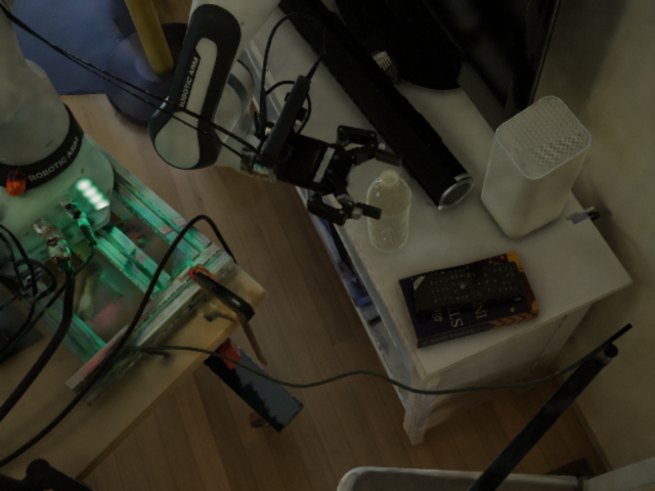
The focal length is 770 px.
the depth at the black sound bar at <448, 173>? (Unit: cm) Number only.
121
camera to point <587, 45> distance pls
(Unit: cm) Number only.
113
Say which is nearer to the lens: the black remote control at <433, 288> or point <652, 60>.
point <652, 60>
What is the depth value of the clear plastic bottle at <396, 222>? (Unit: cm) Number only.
114
